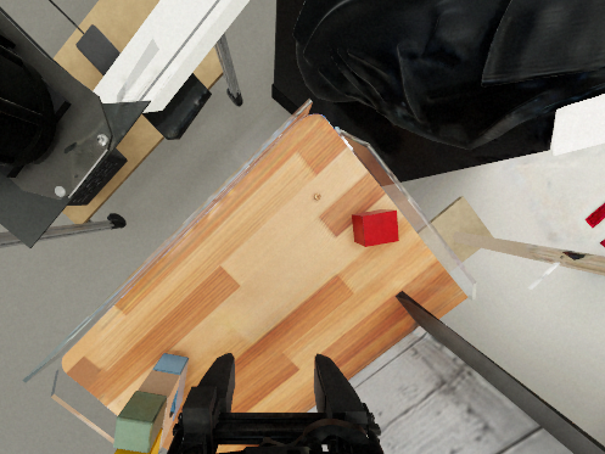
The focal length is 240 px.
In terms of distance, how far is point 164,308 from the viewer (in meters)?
0.231

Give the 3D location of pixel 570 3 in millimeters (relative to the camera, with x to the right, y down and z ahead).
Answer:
(227, -191, 270)

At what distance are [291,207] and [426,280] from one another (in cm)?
16.5

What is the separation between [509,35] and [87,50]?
2.293 feet

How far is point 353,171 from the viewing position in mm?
248

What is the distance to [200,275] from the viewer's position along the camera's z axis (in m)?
0.234

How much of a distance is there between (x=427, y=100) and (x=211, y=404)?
380 mm

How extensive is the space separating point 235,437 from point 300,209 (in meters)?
0.187

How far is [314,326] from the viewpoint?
258mm

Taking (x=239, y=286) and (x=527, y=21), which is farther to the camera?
(x=527, y=21)

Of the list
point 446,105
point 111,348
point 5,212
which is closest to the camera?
point 5,212

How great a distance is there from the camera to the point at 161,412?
169 mm

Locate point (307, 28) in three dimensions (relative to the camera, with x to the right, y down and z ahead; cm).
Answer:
(-0.2, -26.2, 35.7)

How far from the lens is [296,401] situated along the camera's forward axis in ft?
0.865

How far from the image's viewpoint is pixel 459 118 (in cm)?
33.1

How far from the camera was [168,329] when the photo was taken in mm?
233

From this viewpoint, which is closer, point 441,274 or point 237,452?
point 237,452
